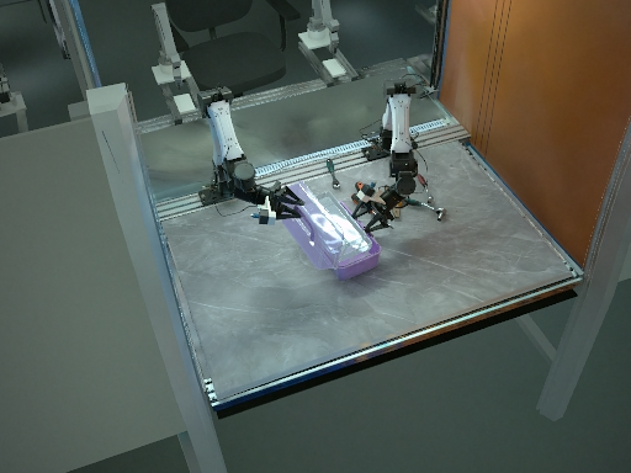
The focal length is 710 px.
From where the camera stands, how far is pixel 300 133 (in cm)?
266.7

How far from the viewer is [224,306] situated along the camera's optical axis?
2.10 meters

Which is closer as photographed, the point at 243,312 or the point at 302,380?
the point at 302,380

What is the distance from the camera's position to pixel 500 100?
236.8cm

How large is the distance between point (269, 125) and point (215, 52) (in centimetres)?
112.7

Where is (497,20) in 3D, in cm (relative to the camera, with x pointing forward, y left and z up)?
(225.9, -58.0, 69.0)

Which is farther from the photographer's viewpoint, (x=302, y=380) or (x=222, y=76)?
(x=222, y=76)

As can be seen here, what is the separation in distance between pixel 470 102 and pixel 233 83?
1.31 m

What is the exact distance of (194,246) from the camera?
7.462 feet

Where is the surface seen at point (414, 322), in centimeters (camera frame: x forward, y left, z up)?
(203.6, -28.5, -24.6)

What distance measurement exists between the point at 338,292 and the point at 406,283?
20.7 cm

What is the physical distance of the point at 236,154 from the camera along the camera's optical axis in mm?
2106

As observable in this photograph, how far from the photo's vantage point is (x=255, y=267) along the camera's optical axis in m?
2.20

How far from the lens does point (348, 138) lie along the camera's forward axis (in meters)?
2.64

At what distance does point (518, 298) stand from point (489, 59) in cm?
82.1

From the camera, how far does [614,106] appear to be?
6.033ft

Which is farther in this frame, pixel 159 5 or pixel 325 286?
pixel 159 5
